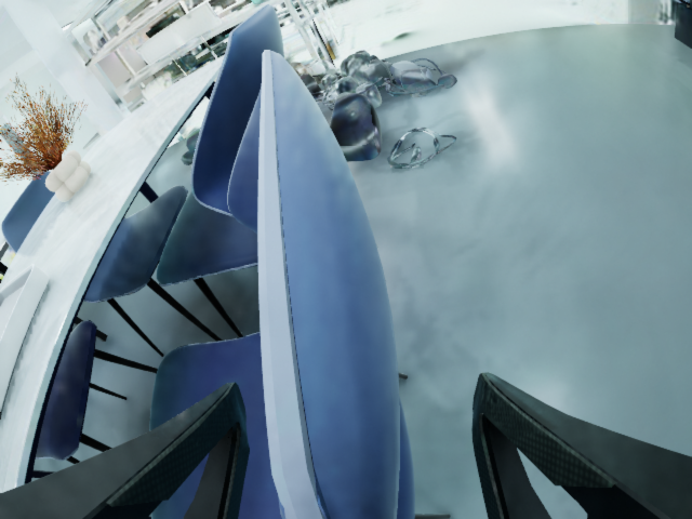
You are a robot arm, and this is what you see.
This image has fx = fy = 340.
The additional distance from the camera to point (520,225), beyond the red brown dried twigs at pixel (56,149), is 0.47 meters.
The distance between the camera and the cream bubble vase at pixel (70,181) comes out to 0.55 meters.
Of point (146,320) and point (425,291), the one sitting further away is point (146,320).
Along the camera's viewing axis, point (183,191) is 0.98 meters out.
